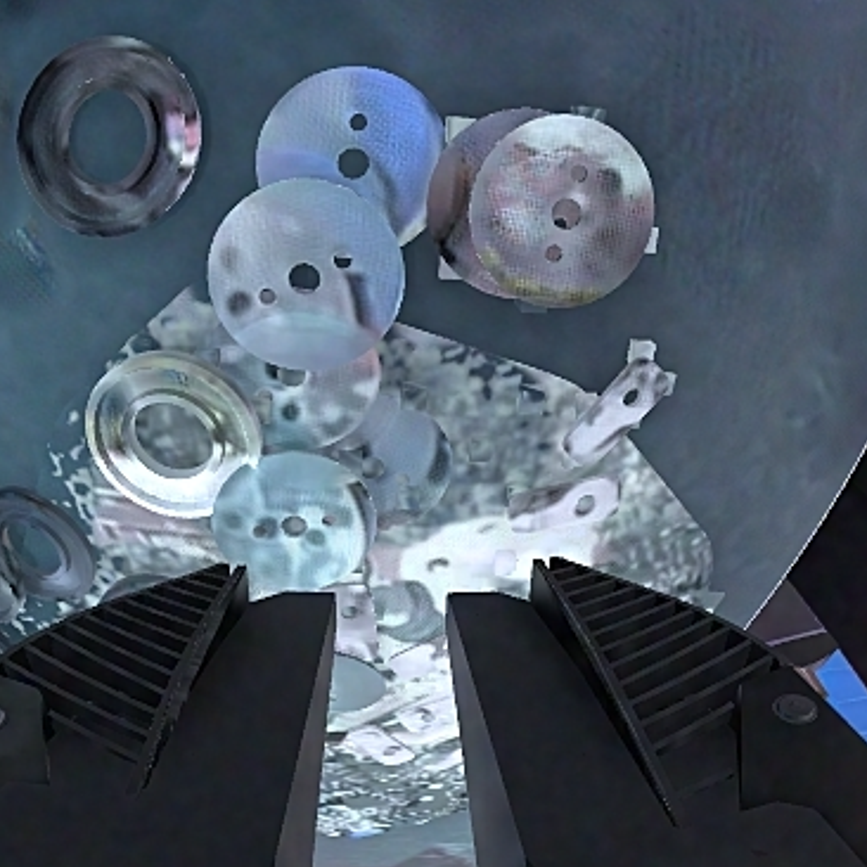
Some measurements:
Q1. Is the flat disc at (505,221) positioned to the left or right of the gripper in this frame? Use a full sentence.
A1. With respect to the fingers, the flat disc at (505,221) is located on the right.

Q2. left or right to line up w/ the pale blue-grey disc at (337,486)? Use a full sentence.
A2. Horizontally, the pale blue-grey disc at (337,486) is offset from the gripper to the left.

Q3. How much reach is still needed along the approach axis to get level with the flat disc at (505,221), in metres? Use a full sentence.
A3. Along the tool axis, the flat disc at (505,221) sits beyond the tool tip by 0.034 metres.

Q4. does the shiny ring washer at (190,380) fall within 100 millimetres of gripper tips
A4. Yes.

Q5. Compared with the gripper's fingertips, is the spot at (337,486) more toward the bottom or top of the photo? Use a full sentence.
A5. The spot at (337,486) is nearer the top of the photo than the gripper's fingertips.

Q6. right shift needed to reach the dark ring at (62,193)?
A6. No.

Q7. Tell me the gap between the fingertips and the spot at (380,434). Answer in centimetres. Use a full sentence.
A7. The gap from the gripper tips to the spot at (380,434) is around 6.1 centimetres.

